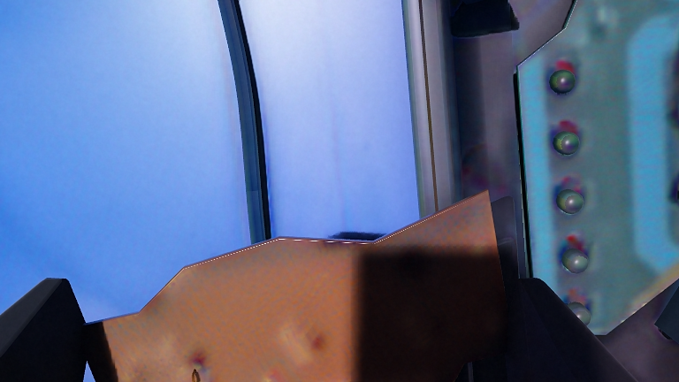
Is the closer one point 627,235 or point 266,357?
point 266,357

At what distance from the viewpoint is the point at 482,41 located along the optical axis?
14.4cm

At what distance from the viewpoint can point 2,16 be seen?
15.3 centimetres

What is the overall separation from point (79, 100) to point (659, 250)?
132 mm

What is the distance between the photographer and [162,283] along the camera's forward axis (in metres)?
0.162

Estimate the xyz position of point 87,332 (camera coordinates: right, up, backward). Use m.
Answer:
(-0.037, -0.021, -0.098)

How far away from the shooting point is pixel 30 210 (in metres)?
0.160

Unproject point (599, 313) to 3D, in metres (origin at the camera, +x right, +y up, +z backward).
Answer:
(0.055, -0.026, -0.144)

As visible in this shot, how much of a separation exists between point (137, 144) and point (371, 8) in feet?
0.204

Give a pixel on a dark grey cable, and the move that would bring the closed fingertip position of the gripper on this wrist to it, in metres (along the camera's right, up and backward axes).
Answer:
(243, 74), offset (-0.014, 0.042, -0.050)

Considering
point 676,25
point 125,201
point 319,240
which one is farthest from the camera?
point 125,201

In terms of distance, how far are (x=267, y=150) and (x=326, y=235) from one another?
0.080 feet

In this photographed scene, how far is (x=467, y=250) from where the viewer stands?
0.097 meters

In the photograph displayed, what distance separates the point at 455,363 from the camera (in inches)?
3.92

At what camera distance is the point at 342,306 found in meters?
0.098

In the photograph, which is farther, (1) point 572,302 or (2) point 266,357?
(1) point 572,302

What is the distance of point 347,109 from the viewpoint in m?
0.154
